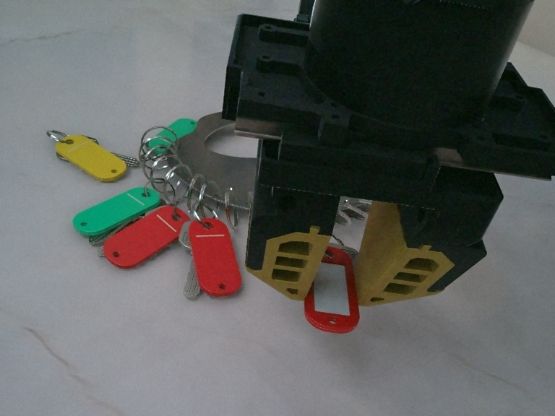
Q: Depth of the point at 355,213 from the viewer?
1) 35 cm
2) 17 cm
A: 1)
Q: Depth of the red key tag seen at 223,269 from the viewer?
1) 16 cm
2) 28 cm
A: 2)
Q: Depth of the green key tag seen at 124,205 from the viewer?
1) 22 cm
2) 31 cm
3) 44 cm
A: 2)
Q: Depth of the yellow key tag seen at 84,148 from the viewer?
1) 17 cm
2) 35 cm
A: 2)
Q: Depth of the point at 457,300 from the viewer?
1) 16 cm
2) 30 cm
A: 2)
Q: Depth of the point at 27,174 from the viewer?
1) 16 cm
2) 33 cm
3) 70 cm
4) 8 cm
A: 2)
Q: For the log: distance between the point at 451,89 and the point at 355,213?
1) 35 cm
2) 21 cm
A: 2)
